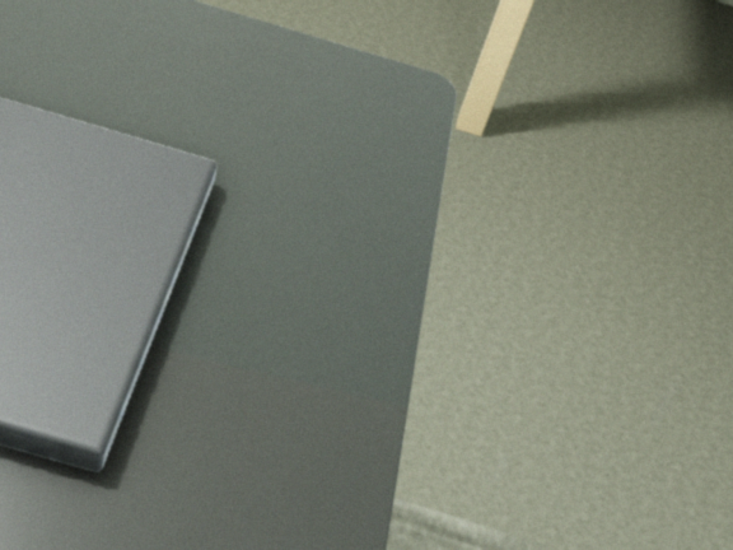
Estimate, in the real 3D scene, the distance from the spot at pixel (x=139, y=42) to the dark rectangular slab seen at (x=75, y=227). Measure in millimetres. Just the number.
233

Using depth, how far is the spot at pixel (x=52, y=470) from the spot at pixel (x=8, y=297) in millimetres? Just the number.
108

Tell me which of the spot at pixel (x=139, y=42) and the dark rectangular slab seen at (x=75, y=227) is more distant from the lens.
spot at pixel (x=139, y=42)

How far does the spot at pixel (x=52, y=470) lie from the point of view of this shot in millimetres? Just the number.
577

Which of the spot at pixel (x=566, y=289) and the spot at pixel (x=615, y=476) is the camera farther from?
spot at pixel (x=566, y=289)

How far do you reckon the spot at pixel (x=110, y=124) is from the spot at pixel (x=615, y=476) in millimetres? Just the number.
1056

